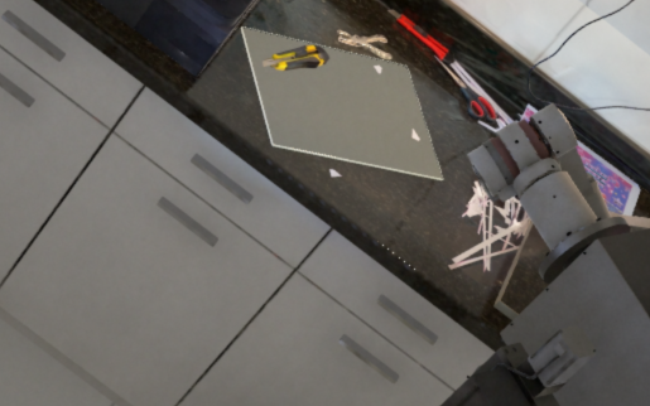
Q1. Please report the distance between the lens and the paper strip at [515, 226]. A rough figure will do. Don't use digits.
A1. three hundred ninety-eight centimetres

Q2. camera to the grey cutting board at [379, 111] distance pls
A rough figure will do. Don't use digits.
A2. three hundred ninety-eight centimetres

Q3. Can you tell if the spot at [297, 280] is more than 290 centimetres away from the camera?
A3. yes

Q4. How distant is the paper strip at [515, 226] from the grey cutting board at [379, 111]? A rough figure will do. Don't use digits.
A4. thirty-six centimetres

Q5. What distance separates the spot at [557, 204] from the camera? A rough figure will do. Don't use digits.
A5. three hundred twenty-six centimetres

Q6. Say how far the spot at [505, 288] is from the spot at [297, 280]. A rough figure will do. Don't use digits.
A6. forty-one centimetres

